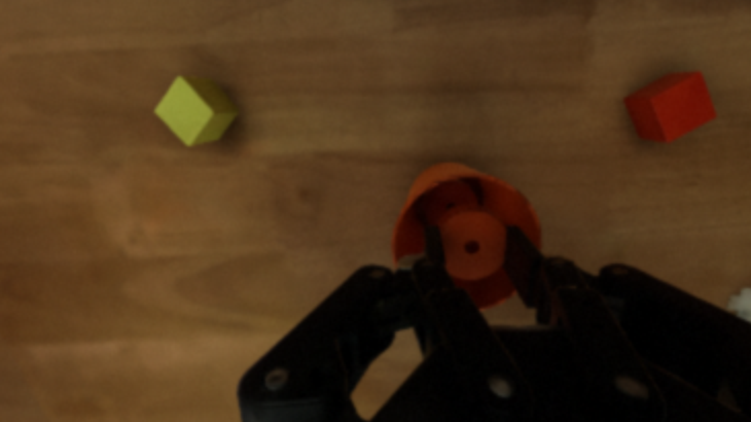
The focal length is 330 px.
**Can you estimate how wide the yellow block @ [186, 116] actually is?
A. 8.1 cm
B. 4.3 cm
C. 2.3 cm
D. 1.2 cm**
B. 4.3 cm

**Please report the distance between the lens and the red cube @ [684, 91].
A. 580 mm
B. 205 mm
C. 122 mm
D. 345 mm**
B. 205 mm

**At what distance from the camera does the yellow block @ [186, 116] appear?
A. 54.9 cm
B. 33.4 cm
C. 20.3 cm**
C. 20.3 cm

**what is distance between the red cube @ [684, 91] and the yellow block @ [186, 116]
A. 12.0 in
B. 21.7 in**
A. 12.0 in

